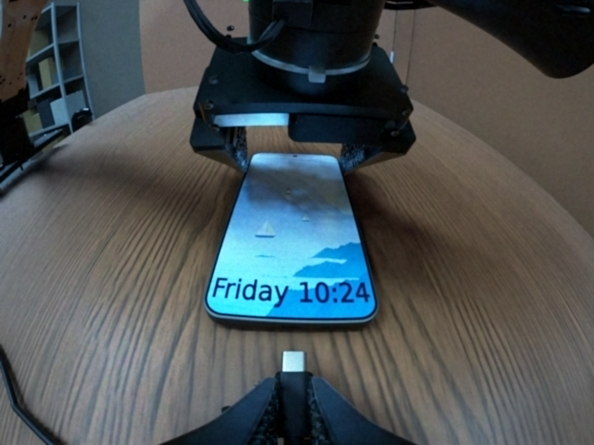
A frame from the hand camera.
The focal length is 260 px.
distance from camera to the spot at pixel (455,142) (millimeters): 314
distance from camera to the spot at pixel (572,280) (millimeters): 110
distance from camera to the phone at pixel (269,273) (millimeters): 113
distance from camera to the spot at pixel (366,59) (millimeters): 94
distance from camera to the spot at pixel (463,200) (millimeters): 186
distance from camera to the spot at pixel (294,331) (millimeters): 101
